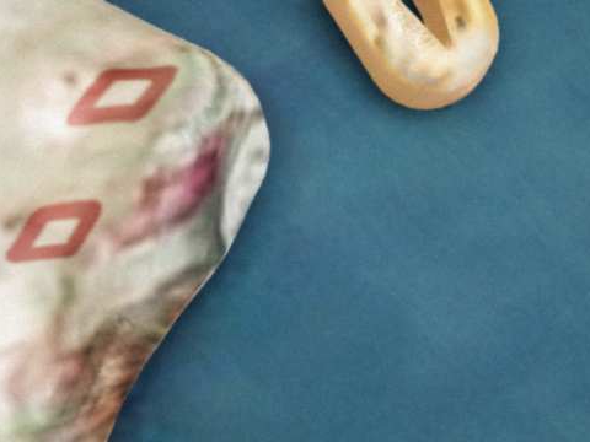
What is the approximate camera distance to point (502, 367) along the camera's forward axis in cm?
53.0

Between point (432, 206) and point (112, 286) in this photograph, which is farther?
point (432, 206)

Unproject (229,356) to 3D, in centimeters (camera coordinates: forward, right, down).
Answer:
(52.9, -1.3, 2.6)

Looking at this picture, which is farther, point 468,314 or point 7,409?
point 468,314

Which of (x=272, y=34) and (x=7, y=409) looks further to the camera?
(x=272, y=34)

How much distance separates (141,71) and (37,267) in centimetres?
4.2

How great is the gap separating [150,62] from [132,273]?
40mm

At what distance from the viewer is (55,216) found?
19.88 inches

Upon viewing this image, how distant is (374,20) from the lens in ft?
1.770

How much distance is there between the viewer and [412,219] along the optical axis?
21.34 inches

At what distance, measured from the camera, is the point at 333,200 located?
543mm

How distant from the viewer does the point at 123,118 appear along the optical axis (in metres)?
0.510

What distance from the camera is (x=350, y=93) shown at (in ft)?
1.814

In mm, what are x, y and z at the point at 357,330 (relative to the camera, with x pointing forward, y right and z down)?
(532, 12, 21)

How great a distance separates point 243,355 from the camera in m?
0.529

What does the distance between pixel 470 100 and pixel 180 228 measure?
0.239ft

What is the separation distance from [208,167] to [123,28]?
3.1cm

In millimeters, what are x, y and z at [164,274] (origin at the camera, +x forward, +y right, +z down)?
(515, -25, 10)

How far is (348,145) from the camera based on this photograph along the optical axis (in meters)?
0.548

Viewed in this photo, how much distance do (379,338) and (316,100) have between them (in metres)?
0.053
